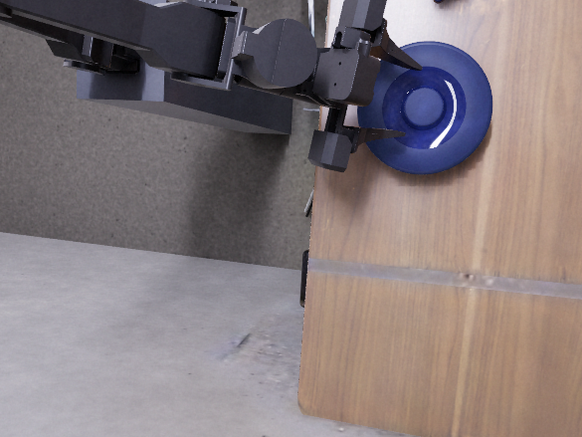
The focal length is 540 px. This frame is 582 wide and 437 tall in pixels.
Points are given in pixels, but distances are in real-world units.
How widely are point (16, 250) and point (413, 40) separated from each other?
1.392m

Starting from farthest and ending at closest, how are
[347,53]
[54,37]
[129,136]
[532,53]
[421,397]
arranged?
[129,136] > [421,397] > [532,53] > [54,37] > [347,53]

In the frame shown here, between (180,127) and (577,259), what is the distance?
127.5cm

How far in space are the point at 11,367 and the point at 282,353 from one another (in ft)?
1.479

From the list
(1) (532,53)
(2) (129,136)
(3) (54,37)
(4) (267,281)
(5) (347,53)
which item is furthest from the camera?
(2) (129,136)

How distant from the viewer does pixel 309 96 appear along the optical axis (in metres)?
0.556

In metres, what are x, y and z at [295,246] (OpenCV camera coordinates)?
(0.015, 0.085, 1.648)

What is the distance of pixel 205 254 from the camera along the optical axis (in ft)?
5.621

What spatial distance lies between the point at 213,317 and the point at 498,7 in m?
0.800

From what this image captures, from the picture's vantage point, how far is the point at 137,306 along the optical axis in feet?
3.920

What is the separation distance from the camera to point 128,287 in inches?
52.50

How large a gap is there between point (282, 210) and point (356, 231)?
92.2cm

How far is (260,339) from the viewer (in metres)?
1.051

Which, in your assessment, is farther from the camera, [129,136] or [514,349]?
[129,136]

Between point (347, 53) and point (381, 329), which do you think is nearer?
point (347, 53)

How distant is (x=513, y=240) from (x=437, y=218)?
0.321 ft

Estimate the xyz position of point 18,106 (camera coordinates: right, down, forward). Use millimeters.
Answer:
(-914, -376, 1805)

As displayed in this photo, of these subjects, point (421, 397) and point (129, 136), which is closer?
point (421, 397)

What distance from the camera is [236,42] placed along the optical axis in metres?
0.498

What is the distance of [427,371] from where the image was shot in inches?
28.77

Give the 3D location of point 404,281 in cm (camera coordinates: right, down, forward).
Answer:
(15.2, 8.4, 72.6)

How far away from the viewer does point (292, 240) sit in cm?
164.8

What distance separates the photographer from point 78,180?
5.854 ft
